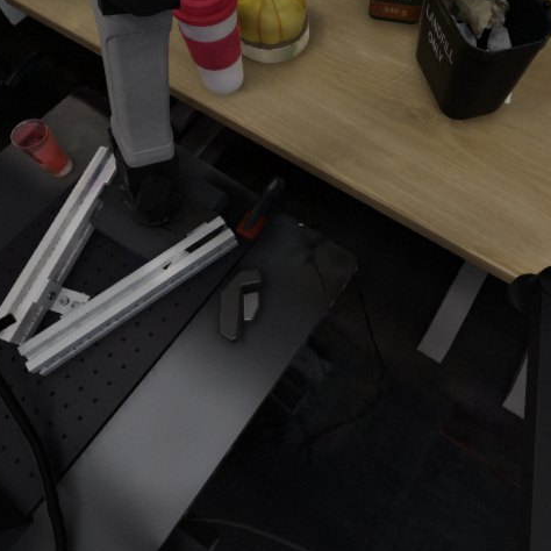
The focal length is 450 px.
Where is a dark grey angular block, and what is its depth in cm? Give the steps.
Pixel: (227, 316)
Edges: (233, 342), (244, 270)
Span in the image = sqrt((244 - 233)^2 + (342 - 270)^2) = 73 px
Physical span: about 10.0 cm
Depth = focal length * physical span / span in the image = 450 * 10.0 / 73 = 61.6 cm
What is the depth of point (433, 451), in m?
1.22
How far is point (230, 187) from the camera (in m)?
0.72
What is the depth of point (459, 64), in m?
0.62
